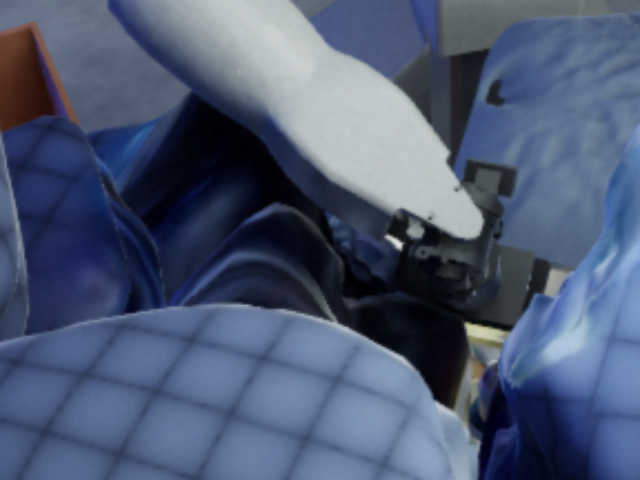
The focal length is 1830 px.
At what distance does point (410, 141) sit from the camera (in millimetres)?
1363

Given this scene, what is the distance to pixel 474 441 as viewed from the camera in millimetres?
1477

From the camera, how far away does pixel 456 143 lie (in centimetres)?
212.8

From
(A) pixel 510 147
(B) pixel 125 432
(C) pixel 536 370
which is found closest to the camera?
(B) pixel 125 432

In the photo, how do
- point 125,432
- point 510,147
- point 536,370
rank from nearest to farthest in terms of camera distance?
1. point 125,432
2. point 536,370
3. point 510,147

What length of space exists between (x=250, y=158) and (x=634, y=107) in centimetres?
38.1

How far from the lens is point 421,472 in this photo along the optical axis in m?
1.03

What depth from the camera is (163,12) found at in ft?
4.51

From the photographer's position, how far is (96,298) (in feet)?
4.51

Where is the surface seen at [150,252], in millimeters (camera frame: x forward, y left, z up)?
(1461, 134, -10)

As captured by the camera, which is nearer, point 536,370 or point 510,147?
point 536,370

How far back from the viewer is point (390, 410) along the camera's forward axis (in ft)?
3.46

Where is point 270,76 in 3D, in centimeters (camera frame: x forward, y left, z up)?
(136.9, 3.7, 12.2)

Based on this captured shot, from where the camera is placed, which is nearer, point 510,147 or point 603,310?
point 603,310

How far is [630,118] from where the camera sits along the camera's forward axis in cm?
163.2

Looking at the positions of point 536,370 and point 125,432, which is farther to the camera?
point 536,370

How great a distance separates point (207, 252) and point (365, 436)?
1.492ft

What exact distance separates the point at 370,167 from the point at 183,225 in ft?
0.63

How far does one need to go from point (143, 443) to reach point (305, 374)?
10.3cm

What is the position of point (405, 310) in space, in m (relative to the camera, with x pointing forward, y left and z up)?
(1.480, -0.069, -0.057)

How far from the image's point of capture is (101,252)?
1407 mm

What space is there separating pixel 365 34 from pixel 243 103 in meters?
0.99

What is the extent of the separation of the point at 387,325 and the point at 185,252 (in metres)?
0.17
